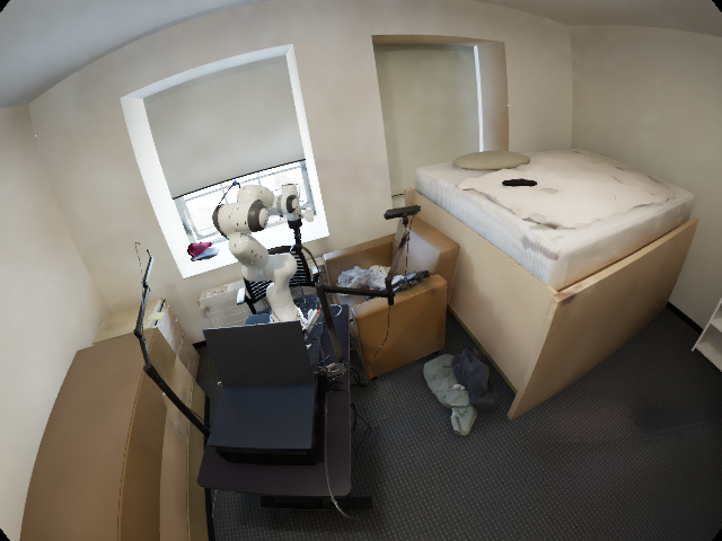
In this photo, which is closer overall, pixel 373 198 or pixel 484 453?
pixel 484 453

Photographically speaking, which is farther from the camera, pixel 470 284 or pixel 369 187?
pixel 369 187

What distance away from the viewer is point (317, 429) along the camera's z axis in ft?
3.424

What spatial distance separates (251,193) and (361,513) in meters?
1.611

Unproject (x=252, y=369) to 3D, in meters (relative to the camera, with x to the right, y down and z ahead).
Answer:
(-0.411, 0.373, 1.063)

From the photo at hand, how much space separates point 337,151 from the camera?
203.3cm

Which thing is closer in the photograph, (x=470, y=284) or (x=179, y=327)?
(x=470, y=284)

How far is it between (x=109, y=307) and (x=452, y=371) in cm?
277.6

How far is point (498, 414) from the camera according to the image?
161.2 cm

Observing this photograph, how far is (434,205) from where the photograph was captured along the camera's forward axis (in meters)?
1.984

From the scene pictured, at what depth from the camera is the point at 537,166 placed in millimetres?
1800

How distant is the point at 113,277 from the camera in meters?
1.888

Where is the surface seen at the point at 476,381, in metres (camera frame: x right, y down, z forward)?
(0.669, 0.642, 1.602)

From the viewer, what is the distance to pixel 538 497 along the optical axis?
110.6 cm

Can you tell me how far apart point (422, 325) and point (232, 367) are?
1177 millimetres

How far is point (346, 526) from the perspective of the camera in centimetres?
118.1

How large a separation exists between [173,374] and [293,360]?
3.572ft

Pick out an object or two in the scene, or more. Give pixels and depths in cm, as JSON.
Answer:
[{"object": "sage-green crumpled fabric", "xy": [455, 395], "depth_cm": 170.0}, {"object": "laptop", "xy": [256, 365], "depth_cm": 105.9}]
